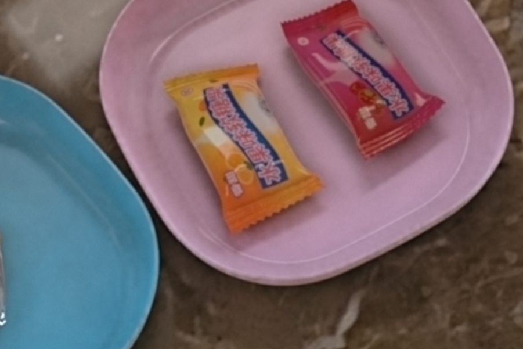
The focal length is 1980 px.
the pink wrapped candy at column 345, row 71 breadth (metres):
0.030
